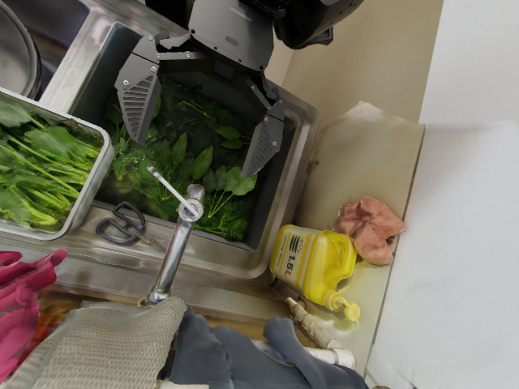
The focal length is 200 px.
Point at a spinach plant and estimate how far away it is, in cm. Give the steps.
Pixel: (189, 171)
Opposite edges: (189, 160), (202, 175)
Size in the image = sqrt((202 - 189)^2 + (175 - 160)^2) = 20 px
True size ≈ 6.1 cm
Depth = focal length * true size / size in the image = 200 * 6.1 / 20 = 61.0 cm
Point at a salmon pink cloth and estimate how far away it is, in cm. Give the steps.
Pixel: (370, 224)
Opposite edges: (353, 247), (388, 209)
Size in the image = sqrt((388 - 353)^2 + (247 - 209)^2) = 52 px
True size ≈ 9.0 cm
Depth = focal length * true size / size in the image = 200 * 9.0 / 52 = 34.6 cm
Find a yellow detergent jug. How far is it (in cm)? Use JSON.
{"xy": [295, 262], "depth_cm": 45.1}
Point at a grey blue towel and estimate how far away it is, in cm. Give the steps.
Pixel: (202, 352)
Opposite edges: (176, 344), (230, 367)
Size in the image = sqrt((230 - 176)^2 + (367 - 344)^2) = 59 px
True size ≈ 5.7 cm
Depth = focal length * true size / size in the image = 200 * 5.7 / 59 = 19.3 cm
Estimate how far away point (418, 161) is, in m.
0.359
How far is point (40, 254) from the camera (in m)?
0.321
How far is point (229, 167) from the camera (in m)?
0.666
